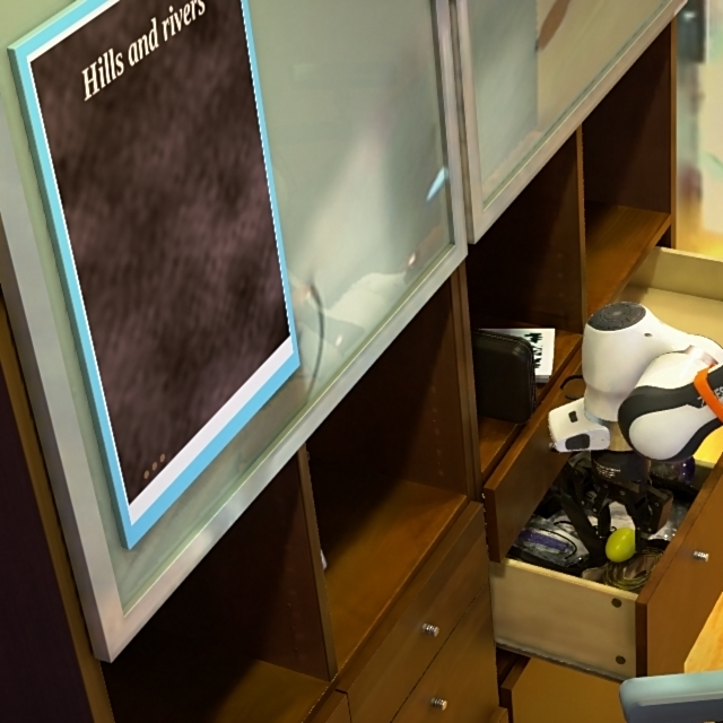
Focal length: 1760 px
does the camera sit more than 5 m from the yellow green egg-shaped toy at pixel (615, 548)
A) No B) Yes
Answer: A)
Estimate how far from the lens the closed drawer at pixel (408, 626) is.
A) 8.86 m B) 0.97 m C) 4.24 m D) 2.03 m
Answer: D)
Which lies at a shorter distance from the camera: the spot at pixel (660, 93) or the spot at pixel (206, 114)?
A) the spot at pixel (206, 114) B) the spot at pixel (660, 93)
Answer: A)
